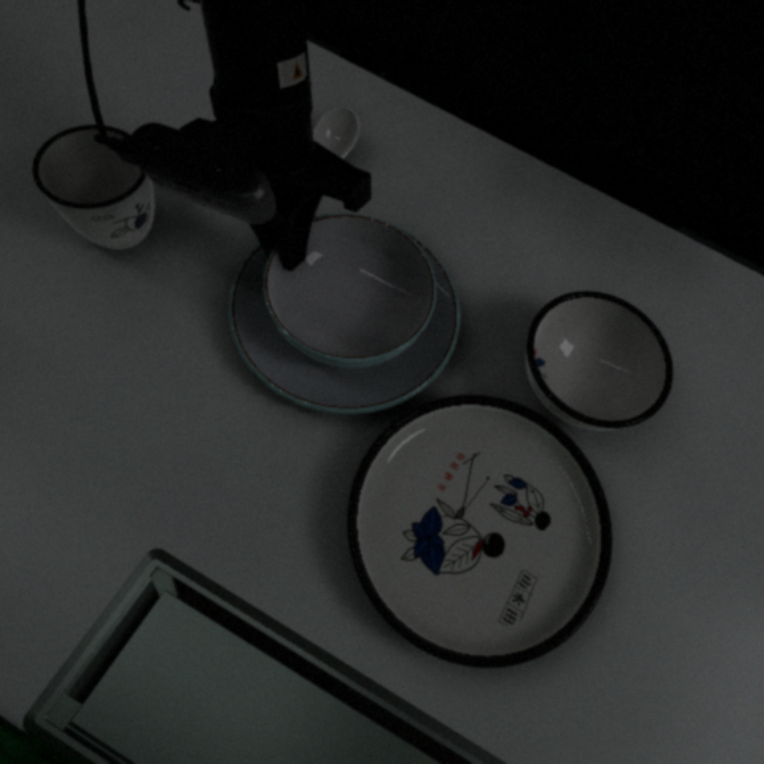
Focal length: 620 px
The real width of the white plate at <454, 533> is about nineteen centimetres.
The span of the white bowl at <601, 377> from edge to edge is twelve centimetres.
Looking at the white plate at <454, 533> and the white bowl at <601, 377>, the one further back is the white bowl.
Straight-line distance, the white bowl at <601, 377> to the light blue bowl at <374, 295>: twenty centimetres.
